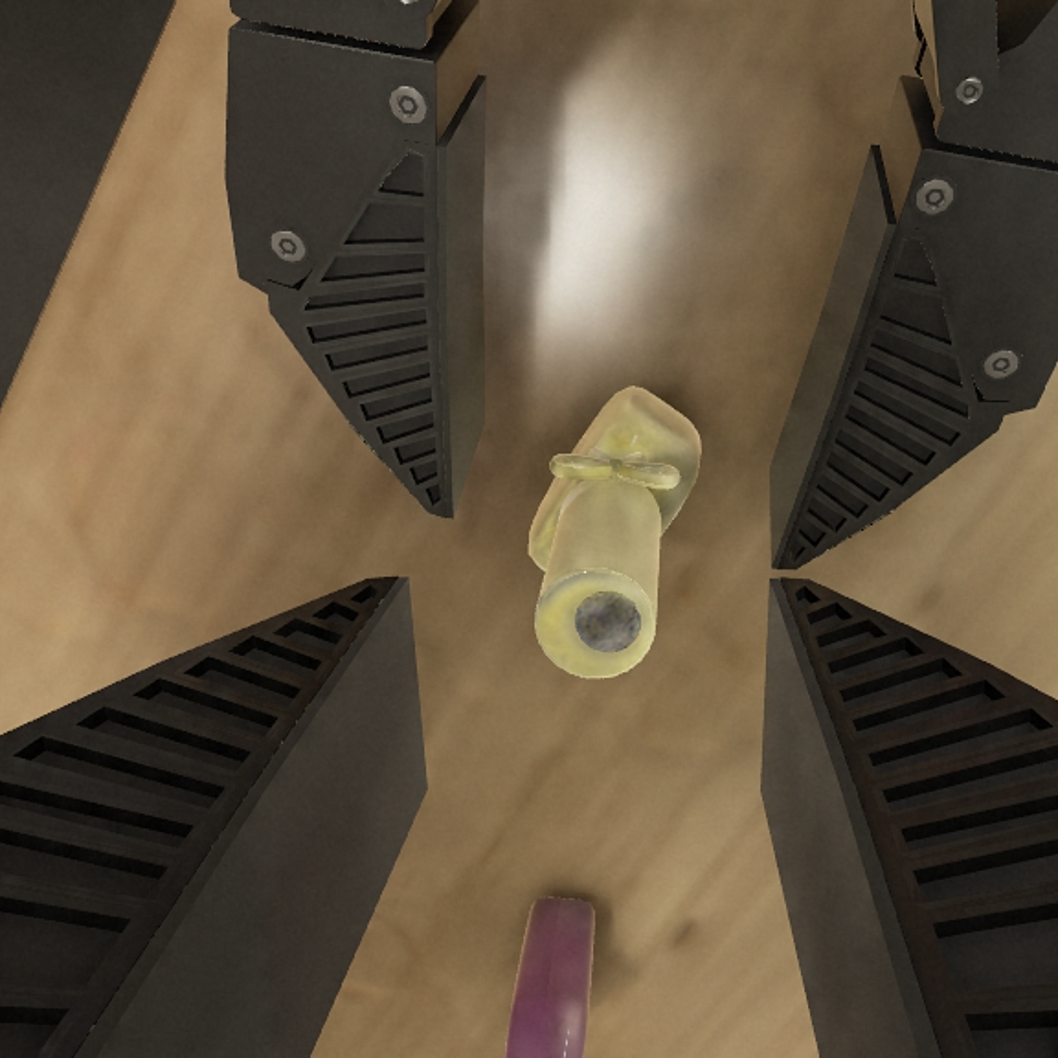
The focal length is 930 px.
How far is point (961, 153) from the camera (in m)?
0.112
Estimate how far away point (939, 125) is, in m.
0.109
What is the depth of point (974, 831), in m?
0.063
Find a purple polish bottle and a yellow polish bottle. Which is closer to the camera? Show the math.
Purple polish bottle: pixel (555, 924), depth ≈ 22.3 cm
Yellow polish bottle: pixel (647, 436), depth ≈ 16.1 cm
Compare the depths: 16.1 < 22.3
Closer to the camera: yellow polish bottle
